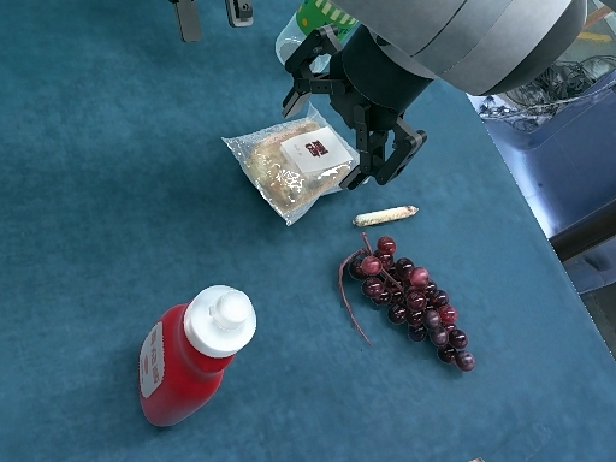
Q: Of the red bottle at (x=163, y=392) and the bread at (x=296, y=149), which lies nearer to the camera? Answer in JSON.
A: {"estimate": "red bottle"}
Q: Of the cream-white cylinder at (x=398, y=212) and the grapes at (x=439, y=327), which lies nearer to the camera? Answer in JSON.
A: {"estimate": "grapes"}
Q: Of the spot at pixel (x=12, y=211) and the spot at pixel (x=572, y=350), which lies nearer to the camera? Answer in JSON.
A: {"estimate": "spot at pixel (x=12, y=211)"}
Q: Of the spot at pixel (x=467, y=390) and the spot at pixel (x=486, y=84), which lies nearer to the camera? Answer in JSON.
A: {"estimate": "spot at pixel (x=486, y=84)"}
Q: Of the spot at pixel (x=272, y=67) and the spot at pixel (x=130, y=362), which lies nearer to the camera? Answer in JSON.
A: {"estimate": "spot at pixel (x=130, y=362)"}
